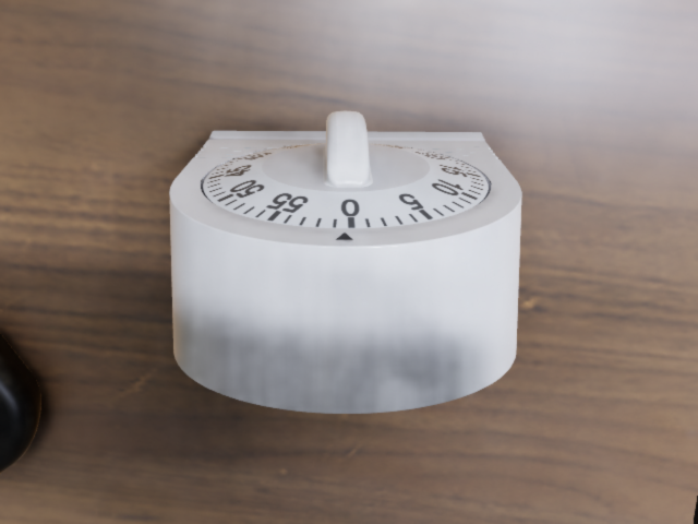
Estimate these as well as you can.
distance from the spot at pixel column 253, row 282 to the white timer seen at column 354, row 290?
18 mm
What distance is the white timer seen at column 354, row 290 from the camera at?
115 mm
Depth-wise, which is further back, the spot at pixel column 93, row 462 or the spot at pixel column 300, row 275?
the spot at pixel column 93, row 462
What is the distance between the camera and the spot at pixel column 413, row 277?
117 mm
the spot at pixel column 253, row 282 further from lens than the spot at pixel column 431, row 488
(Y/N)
N
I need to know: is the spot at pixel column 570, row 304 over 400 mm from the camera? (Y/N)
N
